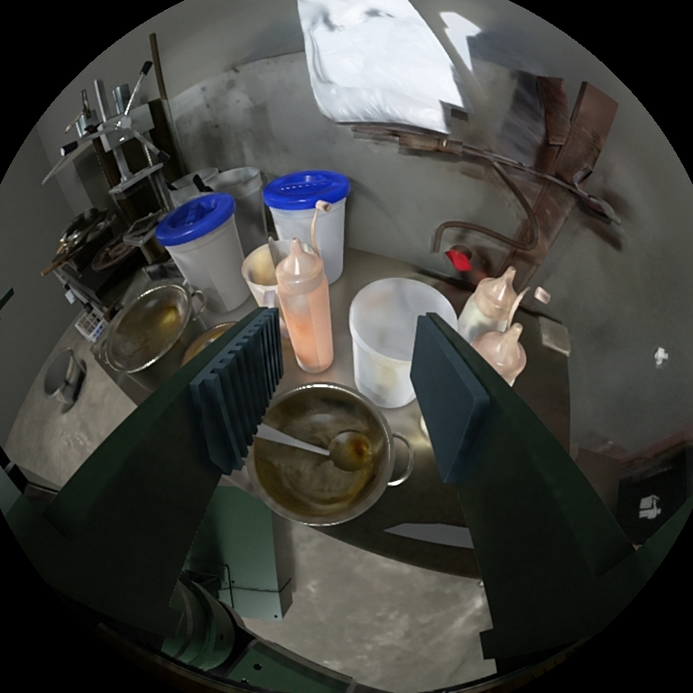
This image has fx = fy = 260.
- What's the camera depth reading for the silver kitchen knife located at (422, 531)? No need to be exact.
- 13 inches
- What's the additional depth of the point at (268, 421) compared with the point at (328, 515)? No need to be exact.
- 3 inches
- Checking: how far is the point at (265, 479) from my camera right now? No need to be exact.
- 13 inches
